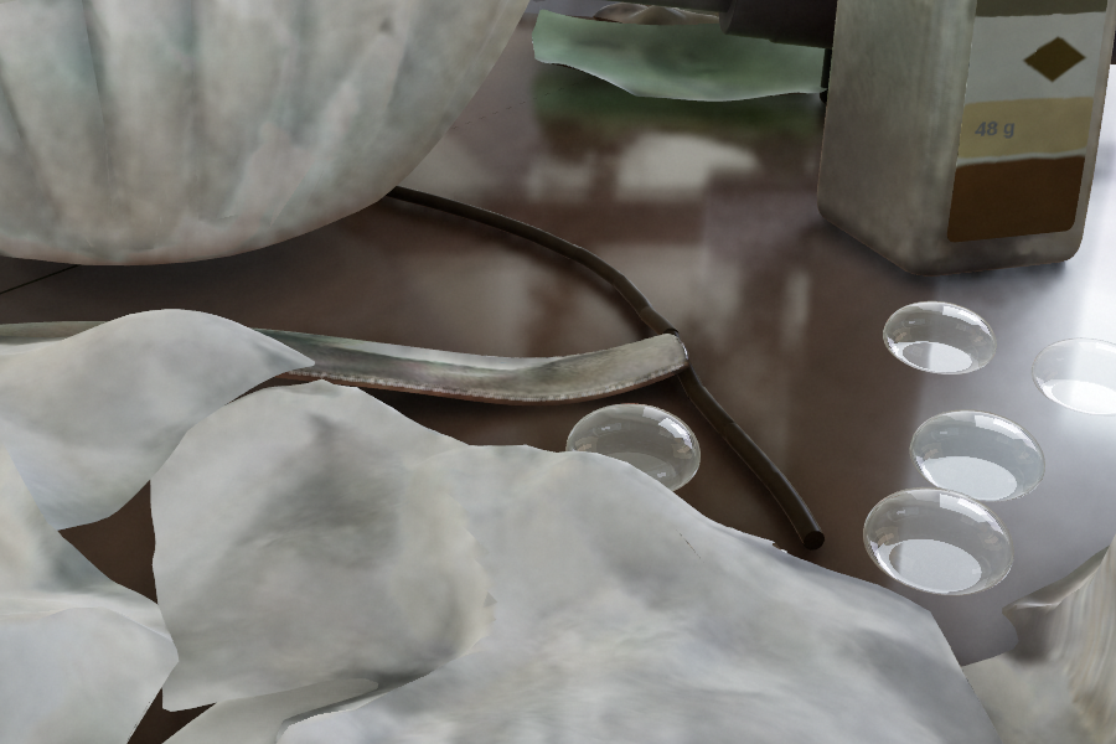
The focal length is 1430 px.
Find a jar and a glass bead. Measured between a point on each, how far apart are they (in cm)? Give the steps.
Jar: pixel (941, 40), depth: about 26.5 cm
Glass bead: pixel (970, 336), depth: about 23.9 cm
Gap in the image plane: about 5.4 cm
Depth gap = 26.5 - 23.9 = 2.6 cm
Total distance = sqrt(gap in the image plane^2 + depth gap^2) = sqrt(5.4^2 + 2.6^2) = 6.0 cm
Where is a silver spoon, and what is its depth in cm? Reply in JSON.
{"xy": [429, 373], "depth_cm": 22.0}
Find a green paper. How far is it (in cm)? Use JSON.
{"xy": [579, 45], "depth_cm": 43.3}
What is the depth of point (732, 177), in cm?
33.9
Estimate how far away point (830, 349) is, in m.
0.250
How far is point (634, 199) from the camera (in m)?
0.320
